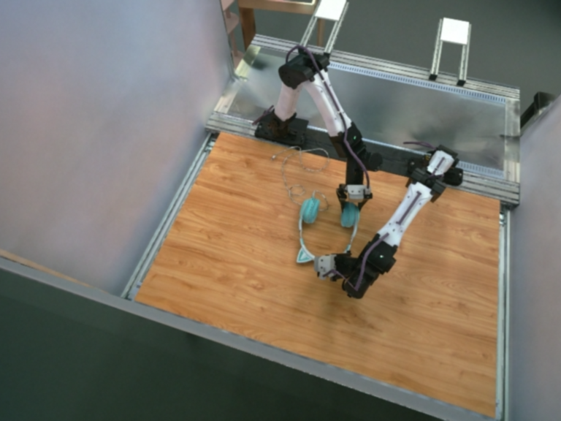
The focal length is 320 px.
Operator: Estimate the distance from the camera to the point at 254,286.
Robot: Around 104.8 cm.
Operator: How far off is the point at 180,365 from whoever took this picture?
Robot: Around 165.3 cm.
Operator: Between the point at 372,309 and the point at 170,414, how much farther out is the latter?
Robot: Around 56.6 cm.
Operator: Estimate how far from the lens the point at 250,361 is.
Robot: Around 164.3 cm.
Operator: How far into the scene is the point at 194,261, counting from the camera?
Robot: Around 109.5 cm.
Operator: Compute the depth of the point at 191,222 in camera coordinates.
Robot: Around 116.0 cm.
Operator: What is the Euclidean distance between the point at 180,365 and the point at 194,261?
Robot: Around 85.6 cm.
